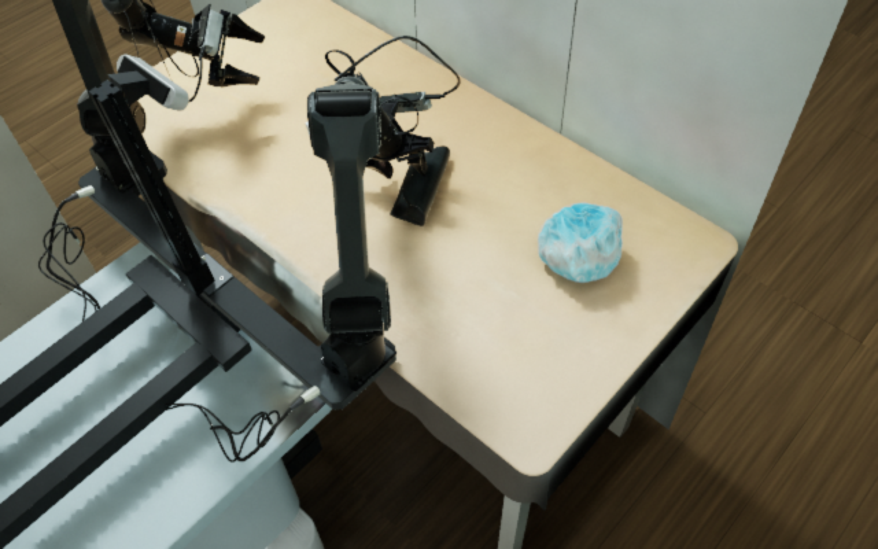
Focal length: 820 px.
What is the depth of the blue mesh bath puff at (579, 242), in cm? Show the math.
Actual size ≈ 14.5 cm
Edge pixels: (537, 242), (622, 242)
Size in pixels = 622 − 537 = 85 px
Depth = focal length × actual size / size in pixels = 820 × 14.5 / 85 = 139.9 cm
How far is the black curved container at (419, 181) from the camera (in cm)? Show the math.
Actual size ≈ 6.8 cm
Edge pixels: (405, 175), (437, 188)
Size in pixels = √((437 − 405)² + (188 − 175)²) = 35 px
Depth = focal length × actual size / size in pixels = 820 × 6.8 / 35 = 159.3 cm
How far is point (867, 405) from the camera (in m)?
2.093
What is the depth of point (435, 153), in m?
1.560
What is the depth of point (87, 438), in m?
1.265
